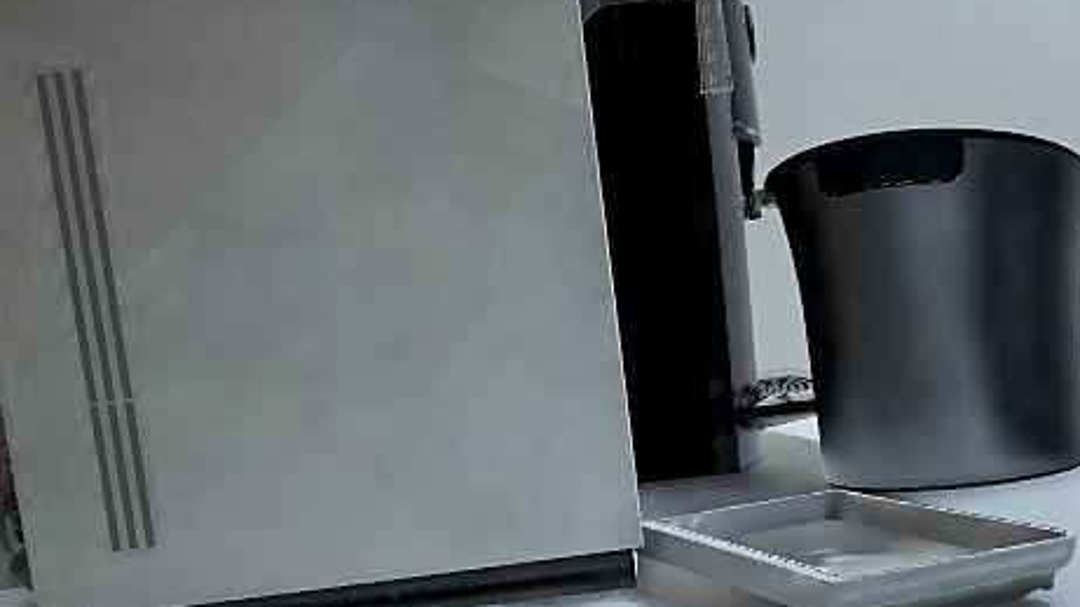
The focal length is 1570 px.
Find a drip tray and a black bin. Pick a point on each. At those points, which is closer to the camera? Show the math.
Drip tray: pixel (807, 594), depth ≈ 50.0 cm
Black bin: pixel (900, 158), depth ≈ 76.6 cm
Depths: 50.0 < 76.6
Closer: drip tray
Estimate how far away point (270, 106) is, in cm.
58.7
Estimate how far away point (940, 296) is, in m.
0.783
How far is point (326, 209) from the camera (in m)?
0.594
